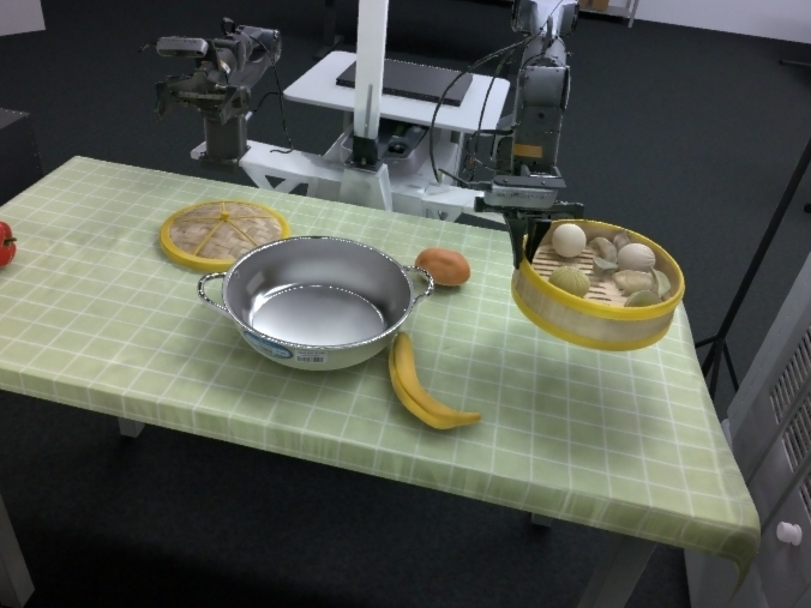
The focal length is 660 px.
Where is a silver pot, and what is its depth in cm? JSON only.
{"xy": [288, 286], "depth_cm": 107.3}
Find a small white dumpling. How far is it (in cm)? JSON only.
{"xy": [638, 283], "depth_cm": 89.6}
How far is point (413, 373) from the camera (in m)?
0.886
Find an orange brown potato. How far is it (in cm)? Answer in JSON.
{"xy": [436, 262], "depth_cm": 108.7}
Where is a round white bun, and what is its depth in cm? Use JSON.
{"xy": [569, 241], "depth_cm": 94.4}
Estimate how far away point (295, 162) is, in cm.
152.6
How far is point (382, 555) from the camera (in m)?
1.491
